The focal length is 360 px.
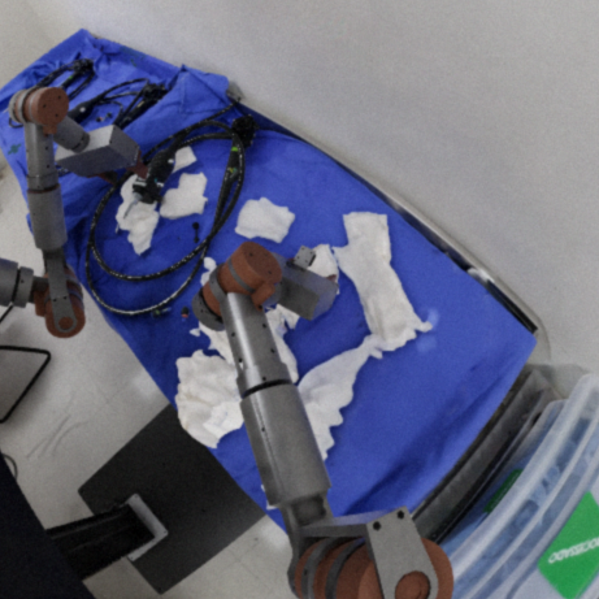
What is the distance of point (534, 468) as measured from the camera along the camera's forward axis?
0.45 meters

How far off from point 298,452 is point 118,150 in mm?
547

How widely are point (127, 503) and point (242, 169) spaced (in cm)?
105.1

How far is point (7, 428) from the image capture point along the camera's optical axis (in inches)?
54.12

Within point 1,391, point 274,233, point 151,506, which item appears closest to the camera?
point 274,233

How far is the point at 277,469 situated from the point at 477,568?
423mm

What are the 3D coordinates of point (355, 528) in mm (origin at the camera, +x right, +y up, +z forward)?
(34, -128, 174)

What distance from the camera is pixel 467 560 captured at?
1.325 feet

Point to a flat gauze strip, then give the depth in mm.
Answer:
(386,294), 689 mm

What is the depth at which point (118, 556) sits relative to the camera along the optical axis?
0.66m

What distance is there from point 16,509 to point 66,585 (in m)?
0.11

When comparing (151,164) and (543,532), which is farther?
(151,164)

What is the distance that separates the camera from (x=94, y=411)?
1419 mm

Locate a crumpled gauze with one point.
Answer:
(213,390)

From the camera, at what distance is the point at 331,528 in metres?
0.20

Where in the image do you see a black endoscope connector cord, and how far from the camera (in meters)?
(241,159), 0.764 meters

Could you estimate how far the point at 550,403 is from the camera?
2.034 ft

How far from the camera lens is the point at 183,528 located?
36.44 inches

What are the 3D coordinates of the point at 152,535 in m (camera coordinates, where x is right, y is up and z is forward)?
(-0.435, -0.721, 0.867)

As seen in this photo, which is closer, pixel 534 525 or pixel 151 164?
pixel 534 525
